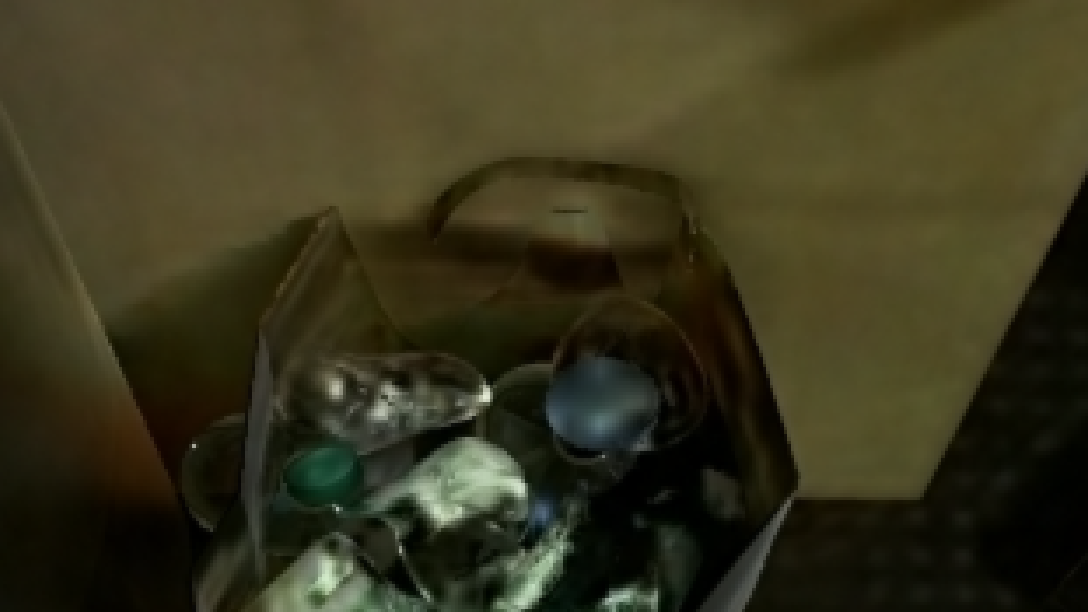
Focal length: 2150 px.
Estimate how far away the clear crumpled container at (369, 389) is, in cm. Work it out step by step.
Actual span ~ 9.7 cm
Opposite edges: (272, 393), (485, 410)
Apparent span = sqrt((485 - 272)**2 + (410 - 393)**2) = 214 px
Distance from the camera = focal length * actual span / apparent span = 2150 * 9.7 / 214 = 97.5 cm
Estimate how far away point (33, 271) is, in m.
0.833
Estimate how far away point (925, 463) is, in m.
1.270
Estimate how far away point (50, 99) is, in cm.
84.5
